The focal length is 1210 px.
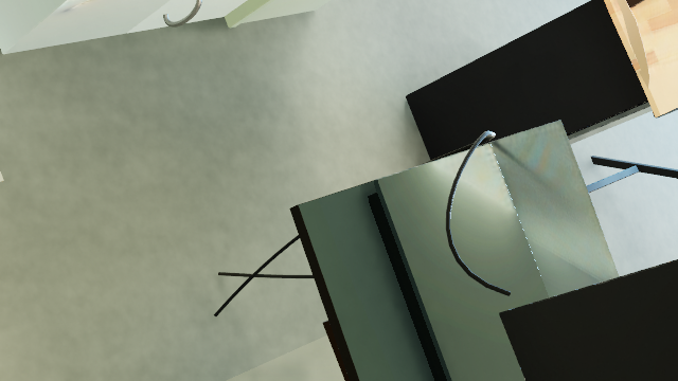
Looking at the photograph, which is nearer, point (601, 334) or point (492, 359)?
point (601, 334)

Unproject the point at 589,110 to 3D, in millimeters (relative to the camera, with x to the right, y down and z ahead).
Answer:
(496, -158, 2404)

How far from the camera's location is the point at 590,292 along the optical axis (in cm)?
144.6

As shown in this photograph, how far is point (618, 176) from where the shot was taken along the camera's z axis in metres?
2.962

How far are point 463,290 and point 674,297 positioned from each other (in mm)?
369

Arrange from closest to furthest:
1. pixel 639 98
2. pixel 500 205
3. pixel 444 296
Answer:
pixel 444 296 < pixel 500 205 < pixel 639 98

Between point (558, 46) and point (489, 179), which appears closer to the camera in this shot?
point (489, 179)

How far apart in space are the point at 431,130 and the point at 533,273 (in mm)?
956

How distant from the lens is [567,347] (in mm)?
1489

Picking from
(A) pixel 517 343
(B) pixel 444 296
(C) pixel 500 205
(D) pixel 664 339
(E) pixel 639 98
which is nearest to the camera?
(D) pixel 664 339

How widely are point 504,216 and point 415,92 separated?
965 mm

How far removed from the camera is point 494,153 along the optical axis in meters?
1.803

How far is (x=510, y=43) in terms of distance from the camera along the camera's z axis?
2499mm

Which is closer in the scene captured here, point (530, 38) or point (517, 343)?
point (517, 343)

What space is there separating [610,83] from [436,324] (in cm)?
92.0

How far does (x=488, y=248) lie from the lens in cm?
173.4

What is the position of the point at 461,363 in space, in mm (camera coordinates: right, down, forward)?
(164, 232, 1629)

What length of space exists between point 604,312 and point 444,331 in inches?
10.20

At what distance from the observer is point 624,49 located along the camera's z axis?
2.319m

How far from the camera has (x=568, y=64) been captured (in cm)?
241.3

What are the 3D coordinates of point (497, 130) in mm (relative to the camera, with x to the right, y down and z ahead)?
(335, -127, 2573)

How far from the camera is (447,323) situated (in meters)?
1.635

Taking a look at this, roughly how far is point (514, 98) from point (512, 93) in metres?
0.012
